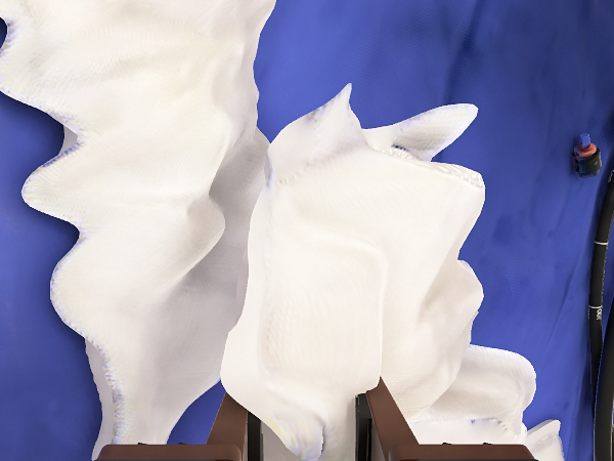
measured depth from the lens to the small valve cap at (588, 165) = 469 millimetres.
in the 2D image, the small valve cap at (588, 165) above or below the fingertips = Above.
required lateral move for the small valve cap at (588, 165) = Right.
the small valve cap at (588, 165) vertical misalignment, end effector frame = 41 millimetres up.
